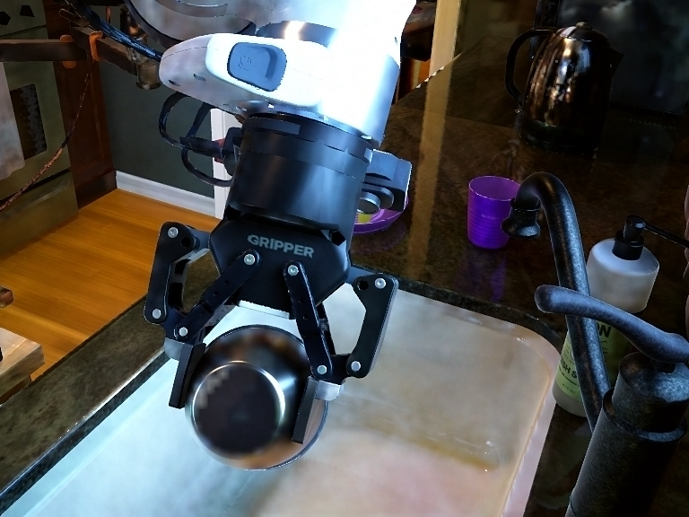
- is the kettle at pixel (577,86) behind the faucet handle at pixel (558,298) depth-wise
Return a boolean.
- True
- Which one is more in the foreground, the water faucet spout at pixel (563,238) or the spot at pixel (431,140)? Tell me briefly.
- That's the water faucet spout at pixel (563,238).
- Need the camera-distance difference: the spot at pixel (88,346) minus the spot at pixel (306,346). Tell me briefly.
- Roughly 14.6 inches.
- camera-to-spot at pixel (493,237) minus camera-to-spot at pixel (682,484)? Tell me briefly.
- My estimate is 12.9 inches.
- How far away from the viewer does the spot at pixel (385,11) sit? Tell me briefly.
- That's 15.0 inches.
